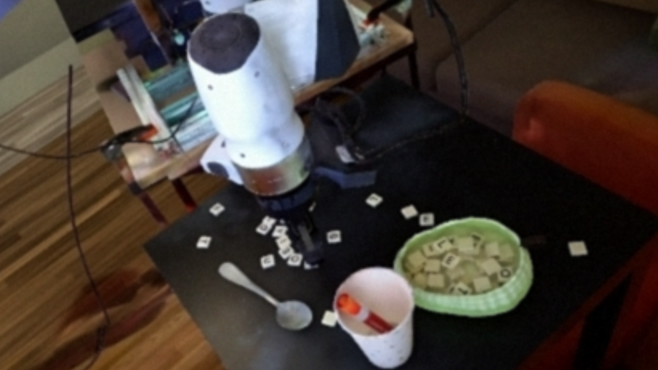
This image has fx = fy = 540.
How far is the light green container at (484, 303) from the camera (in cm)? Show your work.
Physical span ≈ 16.0 cm
Opposite edges: (403, 247), (529, 286)
Span in pixels = √((529 - 403)² + (286 - 247)²) = 132 px
Distance from the camera = focal length × physical span / span in pixels = 540 × 16.0 / 132 = 65.5 cm
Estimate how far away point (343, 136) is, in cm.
61.3
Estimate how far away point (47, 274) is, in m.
2.210
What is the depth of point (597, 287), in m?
0.654
